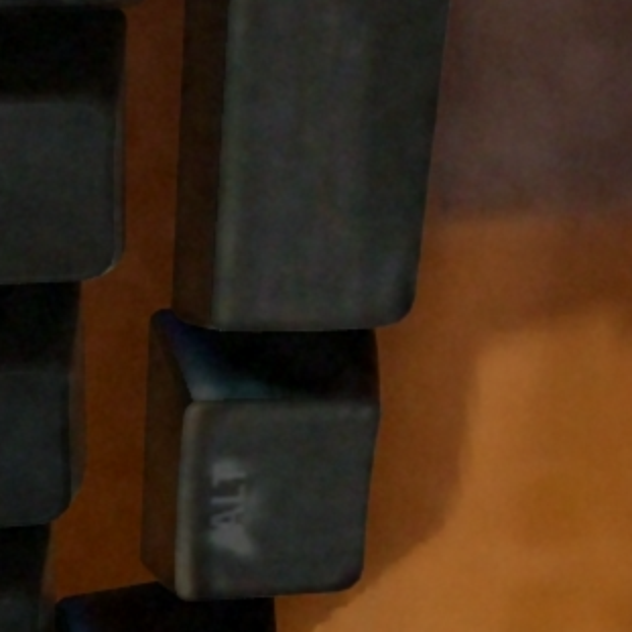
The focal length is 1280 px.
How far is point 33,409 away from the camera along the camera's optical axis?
84mm

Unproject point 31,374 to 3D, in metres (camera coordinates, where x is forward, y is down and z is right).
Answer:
(0.082, 0.004, -0.019)

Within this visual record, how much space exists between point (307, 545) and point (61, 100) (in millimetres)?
41

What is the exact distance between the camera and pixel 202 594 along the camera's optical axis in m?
0.10

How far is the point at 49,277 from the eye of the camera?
8.0 cm

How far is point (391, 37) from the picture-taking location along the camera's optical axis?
83 mm

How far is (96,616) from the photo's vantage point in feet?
0.33

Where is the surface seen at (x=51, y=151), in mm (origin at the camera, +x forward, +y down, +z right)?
(77, -10, -16)

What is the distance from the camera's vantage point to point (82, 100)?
0.249 ft

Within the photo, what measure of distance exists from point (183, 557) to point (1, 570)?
0.045ft

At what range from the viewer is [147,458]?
0.329 ft

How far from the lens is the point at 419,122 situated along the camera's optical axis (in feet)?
0.28

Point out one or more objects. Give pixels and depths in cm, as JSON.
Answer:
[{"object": "black alt keycap", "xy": [236, 427], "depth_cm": 9.2}]
